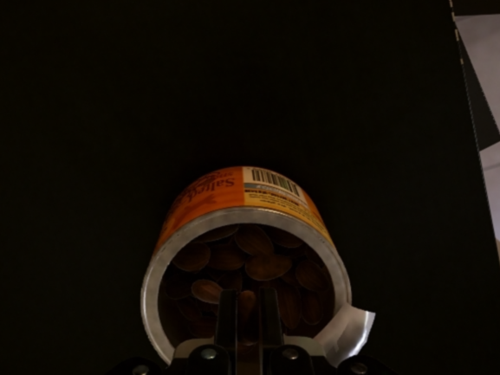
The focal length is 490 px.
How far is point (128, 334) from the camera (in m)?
0.269
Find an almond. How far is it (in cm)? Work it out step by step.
Position in the image: (261, 271)
Opposite edges: (245, 268), (291, 266)
Span in the image = √((291 - 245)² + (268 - 266)²) = 46 px
Physical span ≈ 2.1 cm
Distance from the camera = focal length · physical span / span in the image = 490 · 2.1 / 46 = 22.4 cm
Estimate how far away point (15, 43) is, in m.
0.226
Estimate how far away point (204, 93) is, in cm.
23.4
